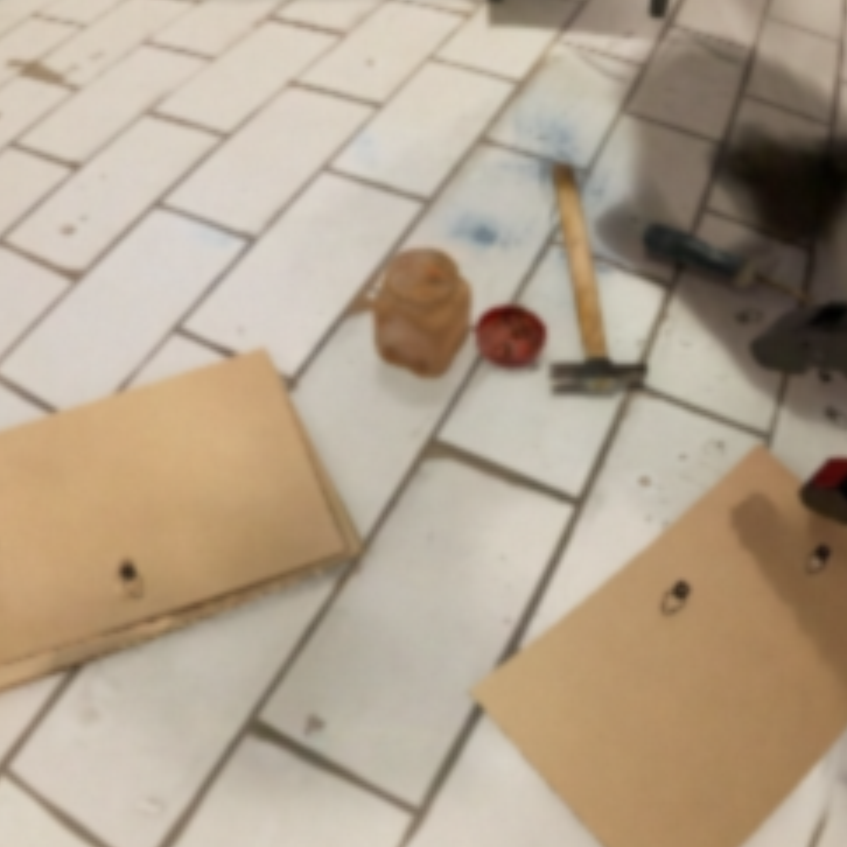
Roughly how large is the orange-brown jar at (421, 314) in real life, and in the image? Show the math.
True size ≈ 10.7 cm
Opposite edges: (421, 249), (421, 377)
Size in pixels = 377 - 249 = 128 px
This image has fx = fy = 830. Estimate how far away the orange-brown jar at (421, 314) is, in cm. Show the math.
Distance from the camera = focal length * true size / size in pixels = 830 * 10.7 / 128 = 69.4 cm
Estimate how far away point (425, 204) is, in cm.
85.7
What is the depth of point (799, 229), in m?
0.811
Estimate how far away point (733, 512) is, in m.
0.599
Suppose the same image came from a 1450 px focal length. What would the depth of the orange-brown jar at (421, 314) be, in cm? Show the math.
Distance from the camera = focal length * true size / size in pixels = 1450 * 10.7 / 128 = 121.2 cm
